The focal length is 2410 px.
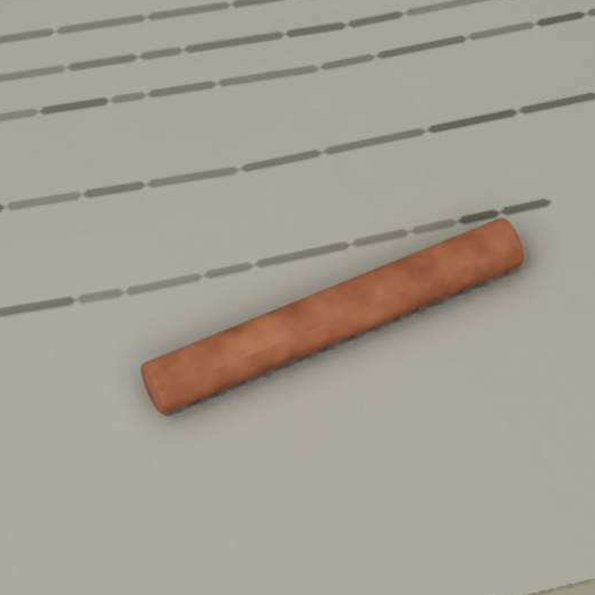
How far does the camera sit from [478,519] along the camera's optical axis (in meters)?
0.483

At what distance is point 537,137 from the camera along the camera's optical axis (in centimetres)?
54.1

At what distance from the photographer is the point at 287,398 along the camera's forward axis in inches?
19.70

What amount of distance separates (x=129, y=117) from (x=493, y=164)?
0.271 feet

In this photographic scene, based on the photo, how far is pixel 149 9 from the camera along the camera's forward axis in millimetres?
564

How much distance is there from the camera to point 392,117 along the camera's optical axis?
0.545 metres

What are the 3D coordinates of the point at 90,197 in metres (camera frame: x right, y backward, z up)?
(-0.046, -0.532, 0.022)

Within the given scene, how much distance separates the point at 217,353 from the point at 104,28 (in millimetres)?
103

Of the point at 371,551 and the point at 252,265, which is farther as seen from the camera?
the point at 252,265

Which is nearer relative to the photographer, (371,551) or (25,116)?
(371,551)

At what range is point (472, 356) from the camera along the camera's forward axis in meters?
0.506

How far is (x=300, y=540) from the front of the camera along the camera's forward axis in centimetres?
48.0

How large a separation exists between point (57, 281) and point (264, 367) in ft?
0.170

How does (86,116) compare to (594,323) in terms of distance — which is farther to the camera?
(86,116)

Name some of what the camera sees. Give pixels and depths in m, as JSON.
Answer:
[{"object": "orange stick", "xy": [272, 337], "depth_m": 0.497}]

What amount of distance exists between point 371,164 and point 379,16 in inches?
1.76

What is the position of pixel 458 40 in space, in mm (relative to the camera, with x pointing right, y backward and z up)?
(37, -558, 60)

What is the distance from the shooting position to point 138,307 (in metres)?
0.514
